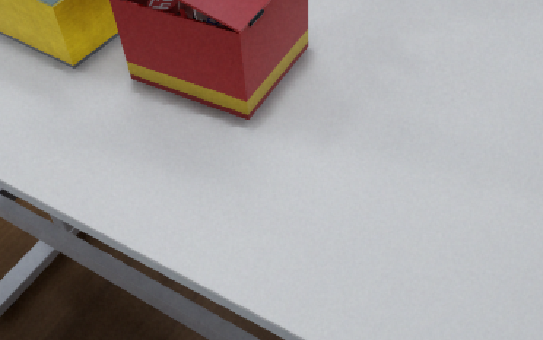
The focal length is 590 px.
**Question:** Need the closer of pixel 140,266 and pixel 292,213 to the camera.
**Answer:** pixel 292,213

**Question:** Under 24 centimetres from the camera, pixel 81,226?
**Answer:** No

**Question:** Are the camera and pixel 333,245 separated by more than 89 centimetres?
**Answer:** No

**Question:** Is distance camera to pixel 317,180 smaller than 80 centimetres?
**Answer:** Yes

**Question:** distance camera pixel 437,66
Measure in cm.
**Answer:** 64.4

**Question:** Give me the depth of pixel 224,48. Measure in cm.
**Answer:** 54.4

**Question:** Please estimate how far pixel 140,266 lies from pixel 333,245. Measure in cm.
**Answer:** 94.2

